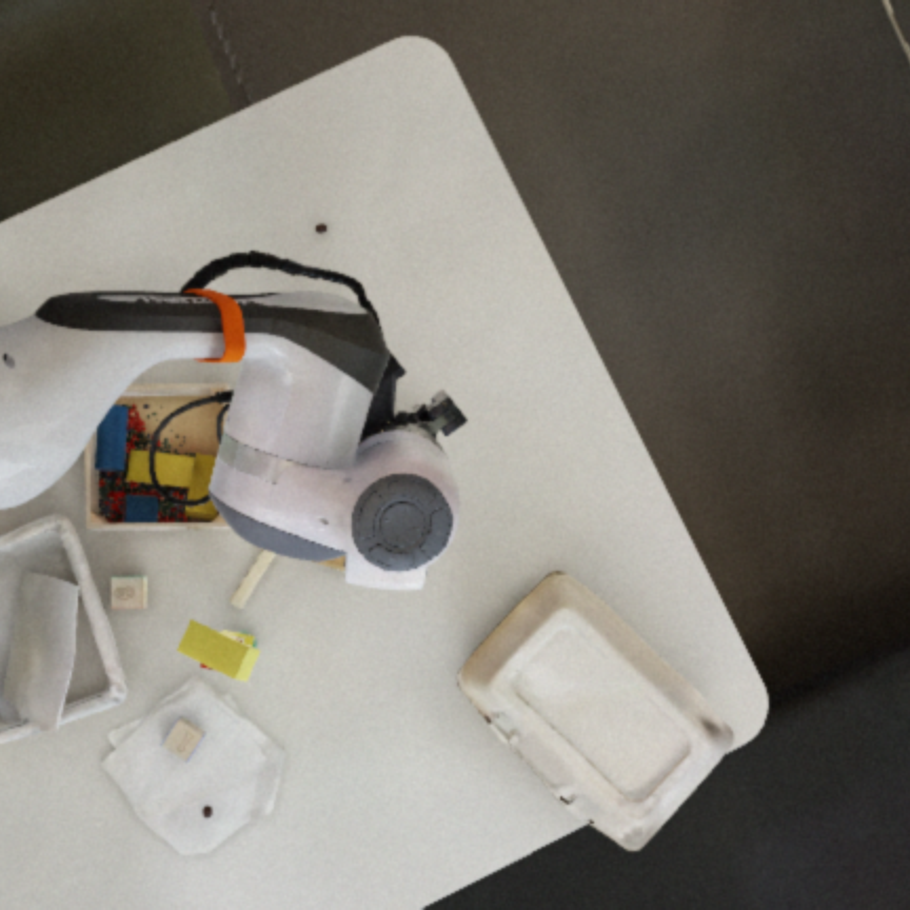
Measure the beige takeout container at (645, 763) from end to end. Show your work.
Actual size ≈ 23.2 cm
Endpoints: (499, 623), (685, 800)
Size in pixels = √((685 - 499)² + (800 - 623)²) = 257 px
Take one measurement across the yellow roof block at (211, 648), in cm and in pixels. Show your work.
Actual size ≈ 6.4 cm
Endpoints: (183, 635), (252, 667)
Size in pixels = √((252 - 183)² + (667 - 635)²) = 76 px
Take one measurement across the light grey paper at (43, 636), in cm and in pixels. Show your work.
Actual size ≈ 13.1 cm
Endpoints: (31, 722), (53, 577)
Size in pixels = √((53 - 31)² + (722 - 577)²) = 147 px
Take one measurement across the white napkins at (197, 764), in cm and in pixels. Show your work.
Actual size ≈ 13.8 cm
Endpoints: (154, 705), (241, 825)
Size in pixels = √((241 - 154)² + (825 - 705)²) = 148 px
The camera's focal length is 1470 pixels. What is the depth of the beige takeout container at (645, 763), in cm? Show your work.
Distance from the camera = focal length · actual size / size in pixels = 1470 · 23.2 / 257 = 132.7 cm
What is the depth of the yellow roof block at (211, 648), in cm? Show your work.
Distance from the camera = focal length · actual size / size in pixels = 1470 · 6.4 / 76 = 123.8 cm
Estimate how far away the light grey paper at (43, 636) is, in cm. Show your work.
Distance from the camera = focal length · actual size / size in pixels = 1470 · 13.1 / 147 = 131.0 cm
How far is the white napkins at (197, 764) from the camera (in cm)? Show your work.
Distance from the camera = focal length · actual size / size in pixels = 1470 · 13.8 / 148 = 137.1 cm
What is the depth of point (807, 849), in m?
1.660
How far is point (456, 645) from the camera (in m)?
1.403
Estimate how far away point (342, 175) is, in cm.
143.4
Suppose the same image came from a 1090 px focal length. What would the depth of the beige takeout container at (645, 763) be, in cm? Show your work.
Distance from the camera = focal length · actual size / size in pixels = 1090 · 23.2 / 257 = 98.4 cm
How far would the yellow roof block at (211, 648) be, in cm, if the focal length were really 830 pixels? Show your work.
Distance from the camera = focal length · actual size / size in pixels = 830 · 6.4 / 76 = 69.9 cm
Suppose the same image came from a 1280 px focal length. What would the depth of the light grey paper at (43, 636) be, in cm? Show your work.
Distance from the camera = focal length · actual size / size in pixels = 1280 · 13.1 / 147 = 114.1 cm
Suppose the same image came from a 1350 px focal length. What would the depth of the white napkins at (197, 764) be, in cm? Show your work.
Distance from the camera = focal length · actual size / size in pixels = 1350 · 13.8 / 148 = 125.9 cm
